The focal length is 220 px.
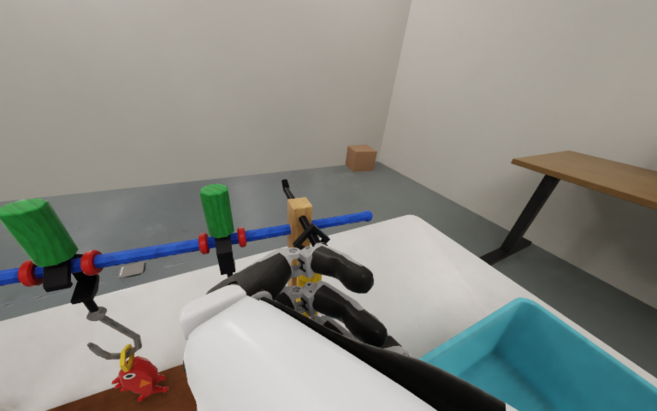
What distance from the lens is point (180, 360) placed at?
0.262 metres

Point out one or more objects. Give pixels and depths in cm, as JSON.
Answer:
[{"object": "redfish", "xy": [137, 378], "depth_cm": 19.1}, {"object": "green handle", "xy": [30, 219], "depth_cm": 10.9}]

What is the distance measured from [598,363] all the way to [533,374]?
68 mm

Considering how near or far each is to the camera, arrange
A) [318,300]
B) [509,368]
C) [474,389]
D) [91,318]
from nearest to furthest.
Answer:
[474,389], [318,300], [91,318], [509,368]

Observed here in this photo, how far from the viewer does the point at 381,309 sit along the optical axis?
1.131 feet

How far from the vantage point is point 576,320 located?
122.2 centimetres

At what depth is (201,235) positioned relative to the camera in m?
0.154

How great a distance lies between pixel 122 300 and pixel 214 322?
15.01 inches

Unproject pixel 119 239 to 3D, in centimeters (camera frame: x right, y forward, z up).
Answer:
(-134.4, 144.1, -21.7)

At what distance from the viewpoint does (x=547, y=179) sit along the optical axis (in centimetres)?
136.3

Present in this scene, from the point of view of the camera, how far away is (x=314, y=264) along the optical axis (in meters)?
0.098

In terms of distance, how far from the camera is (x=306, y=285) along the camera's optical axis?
0.385 feet

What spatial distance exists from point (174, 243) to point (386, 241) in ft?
1.363

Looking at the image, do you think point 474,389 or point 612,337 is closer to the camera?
point 474,389

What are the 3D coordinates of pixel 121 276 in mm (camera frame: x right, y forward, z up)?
(-1095, 1189, -379)

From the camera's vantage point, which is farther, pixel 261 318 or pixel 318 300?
pixel 318 300

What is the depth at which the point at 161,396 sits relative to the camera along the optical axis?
230 mm

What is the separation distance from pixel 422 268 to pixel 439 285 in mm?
42
